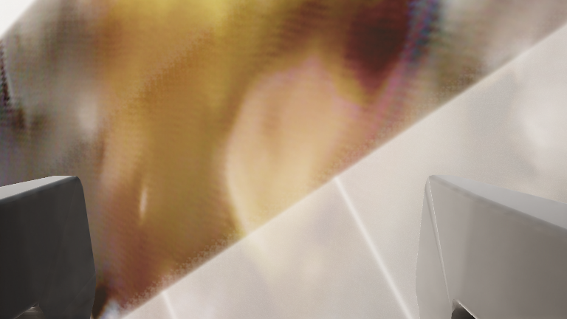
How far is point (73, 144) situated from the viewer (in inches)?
10.77

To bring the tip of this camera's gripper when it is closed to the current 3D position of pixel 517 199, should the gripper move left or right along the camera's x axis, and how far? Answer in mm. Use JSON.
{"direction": "right", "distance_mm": 20}

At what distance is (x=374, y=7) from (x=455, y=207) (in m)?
0.159

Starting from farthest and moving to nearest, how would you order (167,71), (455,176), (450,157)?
(167,71)
(450,157)
(455,176)

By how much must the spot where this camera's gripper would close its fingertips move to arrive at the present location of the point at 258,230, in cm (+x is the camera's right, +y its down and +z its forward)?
(-0.6, 1.6, 15.3)

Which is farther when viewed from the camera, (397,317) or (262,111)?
(262,111)

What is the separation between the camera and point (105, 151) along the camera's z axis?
10.38 inches

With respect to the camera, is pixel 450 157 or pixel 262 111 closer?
pixel 450 157

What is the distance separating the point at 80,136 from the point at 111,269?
0.056 m

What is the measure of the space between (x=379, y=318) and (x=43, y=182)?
0.510 ft

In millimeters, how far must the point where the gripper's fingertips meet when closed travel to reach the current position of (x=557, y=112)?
132

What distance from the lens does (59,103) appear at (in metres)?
0.279

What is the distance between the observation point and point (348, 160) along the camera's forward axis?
209mm

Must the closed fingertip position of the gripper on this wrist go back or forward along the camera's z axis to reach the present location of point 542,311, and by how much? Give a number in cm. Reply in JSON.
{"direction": "back", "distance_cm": 3.2}

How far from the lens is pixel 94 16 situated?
271 mm

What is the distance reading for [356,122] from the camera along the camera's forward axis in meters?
0.208

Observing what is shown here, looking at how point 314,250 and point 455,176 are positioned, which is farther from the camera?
point 314,250

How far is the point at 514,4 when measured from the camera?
0.185 metres

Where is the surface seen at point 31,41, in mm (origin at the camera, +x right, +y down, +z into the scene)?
(-110, -51, 291)

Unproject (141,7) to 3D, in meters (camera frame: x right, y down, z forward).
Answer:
(-0.055, -0.059, 0.258)

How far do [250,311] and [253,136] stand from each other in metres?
0.059

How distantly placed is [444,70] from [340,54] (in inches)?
1.36

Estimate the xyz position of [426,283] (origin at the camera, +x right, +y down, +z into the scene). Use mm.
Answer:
(15, 13, 69)

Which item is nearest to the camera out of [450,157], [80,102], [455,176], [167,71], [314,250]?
[455,176]

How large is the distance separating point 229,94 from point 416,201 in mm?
77

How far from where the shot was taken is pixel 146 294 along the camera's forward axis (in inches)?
9.80

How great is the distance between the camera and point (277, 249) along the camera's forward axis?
0.723ft
